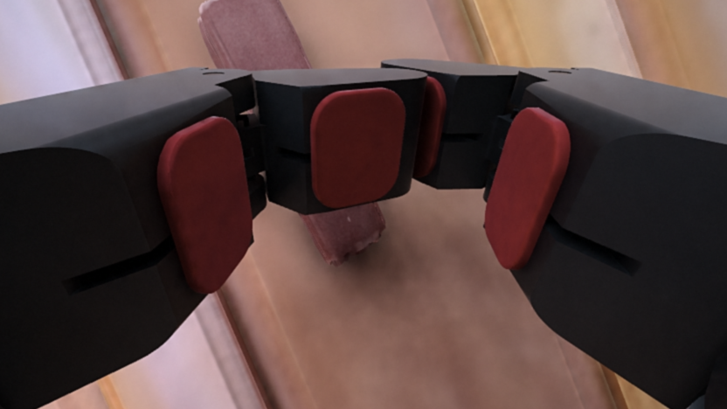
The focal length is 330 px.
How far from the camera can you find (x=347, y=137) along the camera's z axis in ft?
0.322

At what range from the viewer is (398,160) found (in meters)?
0.111

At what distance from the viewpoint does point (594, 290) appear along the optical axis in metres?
0.064

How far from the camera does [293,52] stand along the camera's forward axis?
0.161 m

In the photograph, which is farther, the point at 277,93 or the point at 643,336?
the point at 277,93

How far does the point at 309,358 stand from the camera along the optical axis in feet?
0.580

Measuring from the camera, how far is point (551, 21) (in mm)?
206

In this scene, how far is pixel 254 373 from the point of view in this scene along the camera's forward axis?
0.172m

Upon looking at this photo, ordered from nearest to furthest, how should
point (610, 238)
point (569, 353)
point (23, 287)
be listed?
point (23, 287)
point (610, 238)
point (569, 353)

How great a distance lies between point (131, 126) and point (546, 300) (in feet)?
0.271

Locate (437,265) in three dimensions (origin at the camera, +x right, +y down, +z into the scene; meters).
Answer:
(0.039, 0.037, 0.193)

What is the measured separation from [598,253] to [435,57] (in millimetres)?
165

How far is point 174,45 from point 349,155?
0.478ft

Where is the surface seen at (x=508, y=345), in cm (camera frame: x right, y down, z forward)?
(8.1, 8.4, 19.6)

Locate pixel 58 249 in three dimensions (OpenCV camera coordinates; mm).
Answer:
(-44, 6, 42)

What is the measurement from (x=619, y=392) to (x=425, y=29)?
0.781ft

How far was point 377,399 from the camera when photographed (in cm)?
18.0

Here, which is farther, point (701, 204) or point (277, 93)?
point (277, 93)

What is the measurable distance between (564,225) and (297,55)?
0.454ft

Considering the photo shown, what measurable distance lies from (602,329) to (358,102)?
0.245 feet

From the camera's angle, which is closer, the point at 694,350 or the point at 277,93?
the point at 694,350

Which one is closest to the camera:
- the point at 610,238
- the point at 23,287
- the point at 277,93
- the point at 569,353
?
the point at 23,287

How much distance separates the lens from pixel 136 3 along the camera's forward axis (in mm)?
183
